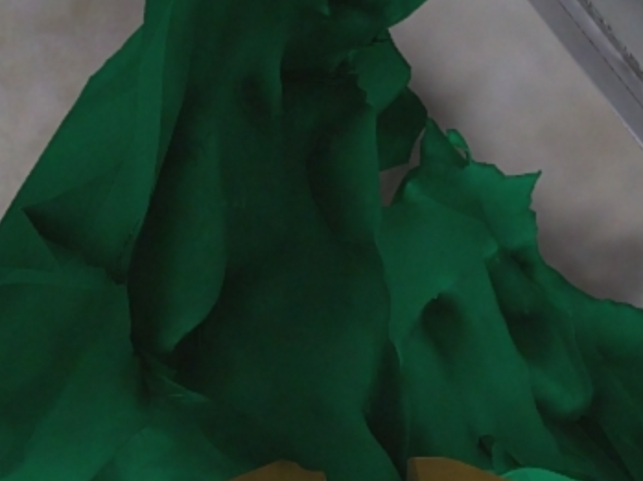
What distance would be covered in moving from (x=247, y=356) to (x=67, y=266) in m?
0.026

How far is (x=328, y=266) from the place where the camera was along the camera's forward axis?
110 mm

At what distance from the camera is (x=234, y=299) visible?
0.329 ft

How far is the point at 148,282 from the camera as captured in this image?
0.098 meters

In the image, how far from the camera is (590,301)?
21.4cm

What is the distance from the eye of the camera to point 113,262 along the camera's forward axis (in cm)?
8.8

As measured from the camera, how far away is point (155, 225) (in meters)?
0.098

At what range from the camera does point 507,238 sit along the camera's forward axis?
209mm

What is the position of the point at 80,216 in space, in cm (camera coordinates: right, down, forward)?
(-2.8, -0.3, 8.9)

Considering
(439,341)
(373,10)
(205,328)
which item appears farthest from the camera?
(439,341)

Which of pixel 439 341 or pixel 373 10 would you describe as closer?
pixel 373 10

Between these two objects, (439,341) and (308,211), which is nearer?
(308,211)

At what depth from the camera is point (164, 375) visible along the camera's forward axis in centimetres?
9.8

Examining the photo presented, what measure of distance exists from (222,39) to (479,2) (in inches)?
6.48

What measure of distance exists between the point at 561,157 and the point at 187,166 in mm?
187

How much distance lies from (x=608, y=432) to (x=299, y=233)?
11.3 centimetres

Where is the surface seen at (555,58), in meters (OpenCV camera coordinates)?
(0.079, -0.062, 0.247)

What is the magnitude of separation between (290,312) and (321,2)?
4.7 cm

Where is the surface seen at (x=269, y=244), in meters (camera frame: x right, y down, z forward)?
(-0.007, 0.000, 0.104)

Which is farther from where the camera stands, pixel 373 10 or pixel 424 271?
pixel 424 271

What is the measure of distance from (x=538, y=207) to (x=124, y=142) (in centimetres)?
19.3

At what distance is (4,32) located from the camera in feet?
0.830

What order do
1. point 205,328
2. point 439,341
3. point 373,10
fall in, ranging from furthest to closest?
point 439,341 → point 373,10 → point 205,328
